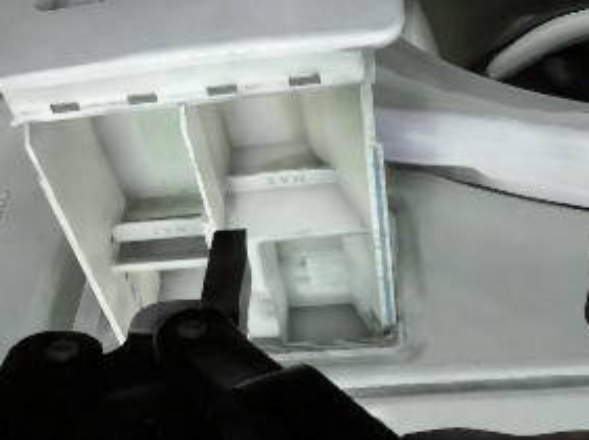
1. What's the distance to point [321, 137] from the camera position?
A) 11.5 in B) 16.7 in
A
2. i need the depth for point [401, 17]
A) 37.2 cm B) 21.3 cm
B
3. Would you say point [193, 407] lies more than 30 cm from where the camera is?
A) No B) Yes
A
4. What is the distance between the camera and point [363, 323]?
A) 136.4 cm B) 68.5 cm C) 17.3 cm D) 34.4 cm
D
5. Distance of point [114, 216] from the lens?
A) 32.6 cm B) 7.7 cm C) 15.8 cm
A
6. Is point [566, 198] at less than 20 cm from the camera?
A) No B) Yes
A
